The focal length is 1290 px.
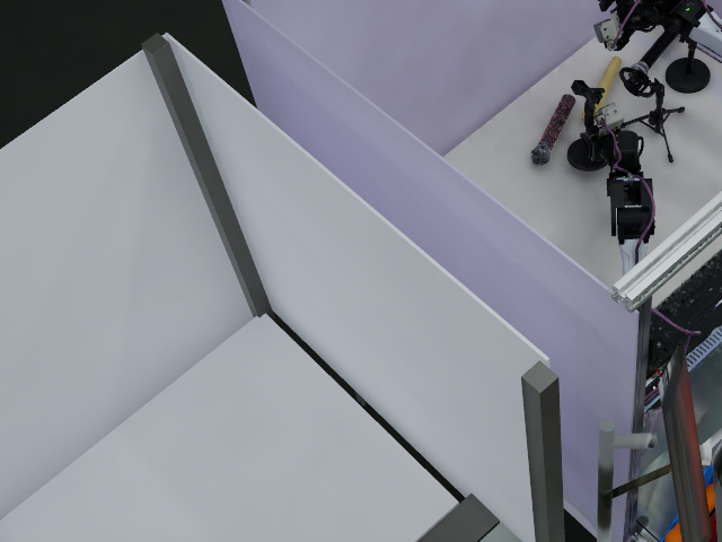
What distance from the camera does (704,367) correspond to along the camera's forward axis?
2928 mm

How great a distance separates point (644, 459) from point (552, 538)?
53.3 centimetres

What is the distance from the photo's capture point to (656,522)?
2.744m

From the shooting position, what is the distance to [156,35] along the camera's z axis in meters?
2.425

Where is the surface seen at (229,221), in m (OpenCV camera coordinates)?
(-0.293, -0.109, 2.865)

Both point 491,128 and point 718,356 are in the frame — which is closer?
point 718,356

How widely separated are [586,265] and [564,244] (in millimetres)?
82

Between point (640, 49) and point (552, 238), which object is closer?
point (552, 238)

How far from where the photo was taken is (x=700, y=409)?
2873 millimetres

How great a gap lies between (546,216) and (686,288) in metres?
0.392

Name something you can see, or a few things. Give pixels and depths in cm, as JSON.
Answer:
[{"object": "red microphone", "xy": [536, 154], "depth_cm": 327.9}, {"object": "black round base stand", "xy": [595, 94], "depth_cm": 308.7}, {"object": "black tripod microphone stand", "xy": [659, 94], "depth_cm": 317.2}]

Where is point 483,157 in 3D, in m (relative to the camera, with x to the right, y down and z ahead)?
(0.320, -0.296, 3.356)

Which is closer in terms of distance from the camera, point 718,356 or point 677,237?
point 677,237

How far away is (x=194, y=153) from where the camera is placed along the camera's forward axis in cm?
264.6

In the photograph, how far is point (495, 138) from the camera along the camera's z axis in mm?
3385

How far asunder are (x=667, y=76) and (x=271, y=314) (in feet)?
4.001

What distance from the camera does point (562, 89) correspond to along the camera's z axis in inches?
135.53

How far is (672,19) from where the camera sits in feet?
9.427
